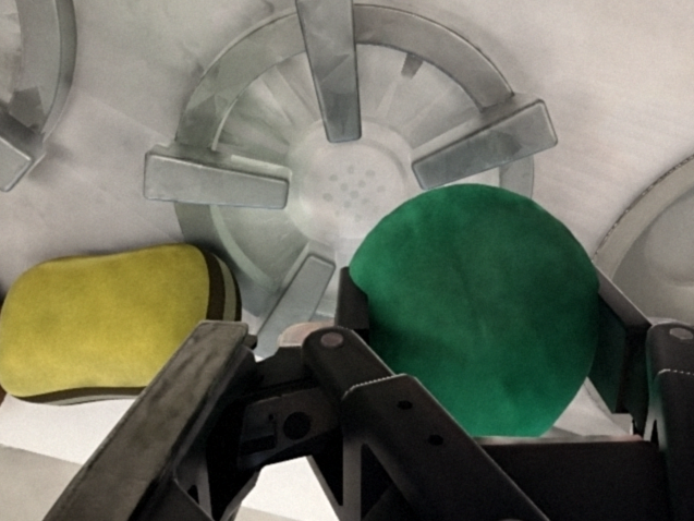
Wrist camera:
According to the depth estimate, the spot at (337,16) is 18.7 cm from the camera.
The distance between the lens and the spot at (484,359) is 13.2 cm.
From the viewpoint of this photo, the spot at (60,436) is 29.7 cm away.
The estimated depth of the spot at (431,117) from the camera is 22.4 cm.
